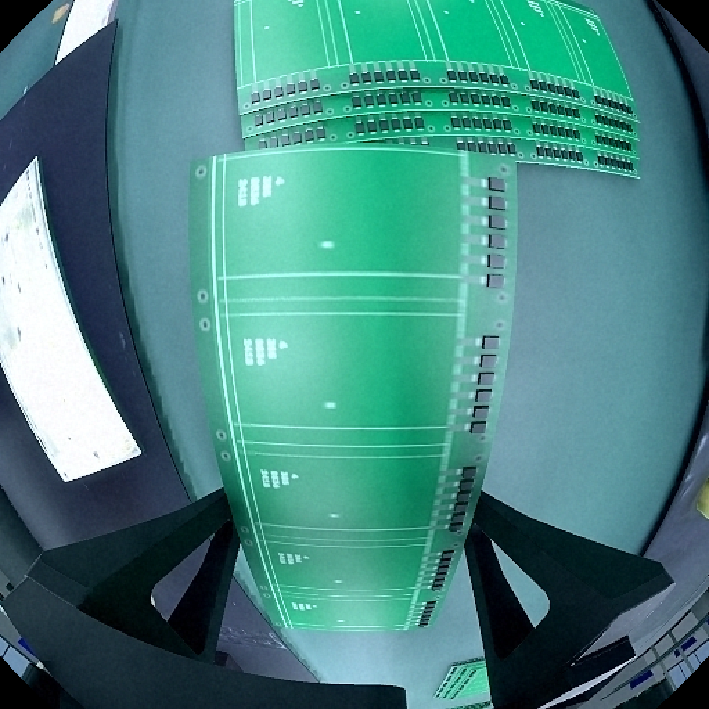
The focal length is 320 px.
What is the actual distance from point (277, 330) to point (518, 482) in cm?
15.9

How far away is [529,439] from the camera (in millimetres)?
148

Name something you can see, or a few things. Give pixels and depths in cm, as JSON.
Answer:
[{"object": "white sheet", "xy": [79, 413], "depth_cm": 13.5}]

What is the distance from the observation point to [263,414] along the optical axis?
0.081 meters

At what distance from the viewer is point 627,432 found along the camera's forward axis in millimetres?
149

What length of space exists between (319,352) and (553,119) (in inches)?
5.54

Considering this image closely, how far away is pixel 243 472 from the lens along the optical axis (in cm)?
8.7

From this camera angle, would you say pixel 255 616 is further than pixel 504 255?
Yes

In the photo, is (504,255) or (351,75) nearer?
(504,255)

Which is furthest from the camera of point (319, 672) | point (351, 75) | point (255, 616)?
point (319, 672)

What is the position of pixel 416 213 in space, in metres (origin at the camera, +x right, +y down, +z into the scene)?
(0.014, -0.032, 0.066)

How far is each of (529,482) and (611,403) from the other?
0.221 feet

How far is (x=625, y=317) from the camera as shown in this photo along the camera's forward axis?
129 mm

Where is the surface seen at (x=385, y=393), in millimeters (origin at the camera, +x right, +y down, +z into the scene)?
(8, 10, 79)

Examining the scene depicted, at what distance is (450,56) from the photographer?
85mm

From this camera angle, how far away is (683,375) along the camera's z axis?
0.138 metres

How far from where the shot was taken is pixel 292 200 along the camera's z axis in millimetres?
66

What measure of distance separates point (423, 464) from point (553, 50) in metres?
0.187
